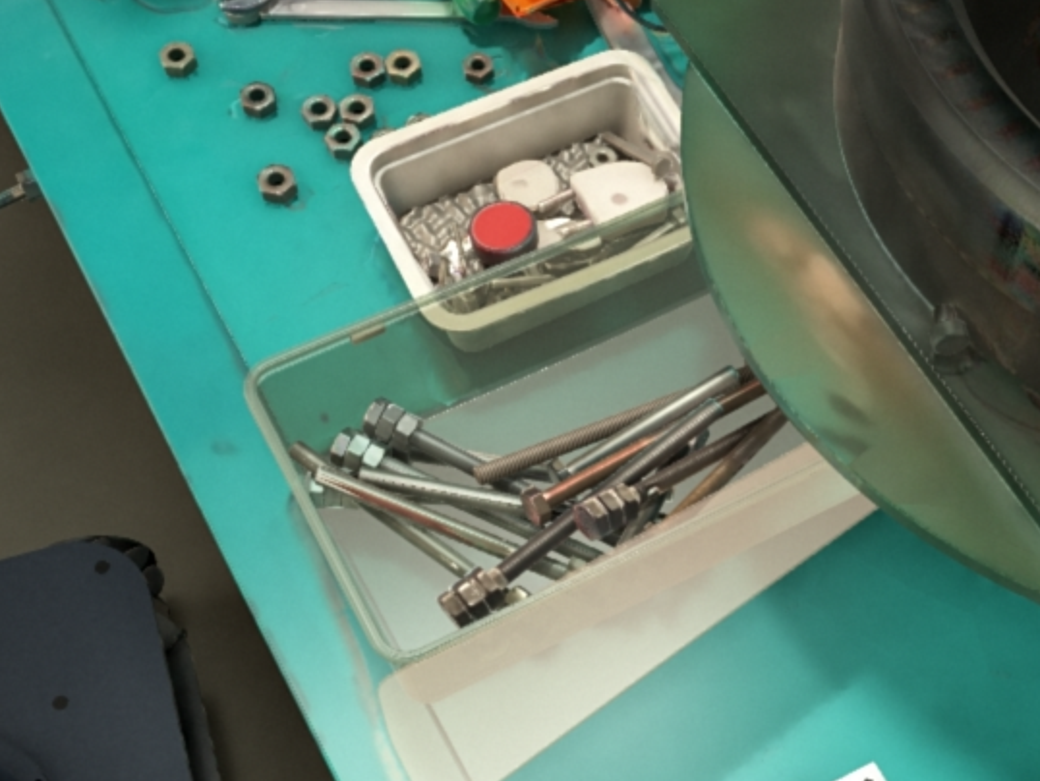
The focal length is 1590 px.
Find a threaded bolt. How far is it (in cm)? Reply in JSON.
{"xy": [484, 478], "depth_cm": 69.7}
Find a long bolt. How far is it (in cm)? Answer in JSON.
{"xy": [468, 609], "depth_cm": 67.1}
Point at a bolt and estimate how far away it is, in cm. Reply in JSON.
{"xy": [470, 538], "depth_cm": 69.2}
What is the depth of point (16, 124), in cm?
81.3
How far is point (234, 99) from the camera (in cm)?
82.5
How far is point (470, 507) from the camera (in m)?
0.706
